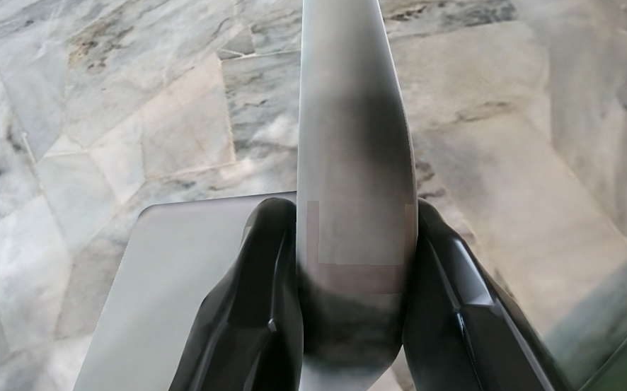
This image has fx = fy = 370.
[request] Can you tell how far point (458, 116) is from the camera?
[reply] about 38.3 in
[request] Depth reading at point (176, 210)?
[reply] about 22.0 in
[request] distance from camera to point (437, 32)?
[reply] about 42.5 in
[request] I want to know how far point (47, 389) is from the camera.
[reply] about 28.8 in
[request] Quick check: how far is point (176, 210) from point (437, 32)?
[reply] about 36.3 in
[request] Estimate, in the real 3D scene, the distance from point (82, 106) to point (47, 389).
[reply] about 25.4 in
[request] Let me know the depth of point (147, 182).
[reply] about 35.2 in
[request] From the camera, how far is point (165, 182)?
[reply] about 35.1 in
